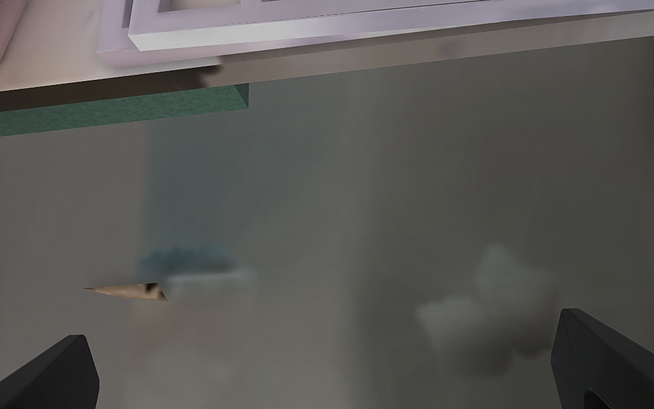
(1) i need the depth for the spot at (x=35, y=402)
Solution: 9.4 cm.
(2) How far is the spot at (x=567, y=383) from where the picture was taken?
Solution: 11.0 cm.
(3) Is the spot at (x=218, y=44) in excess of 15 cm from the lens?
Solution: Yes.
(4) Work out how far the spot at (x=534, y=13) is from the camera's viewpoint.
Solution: 26.4 cm.
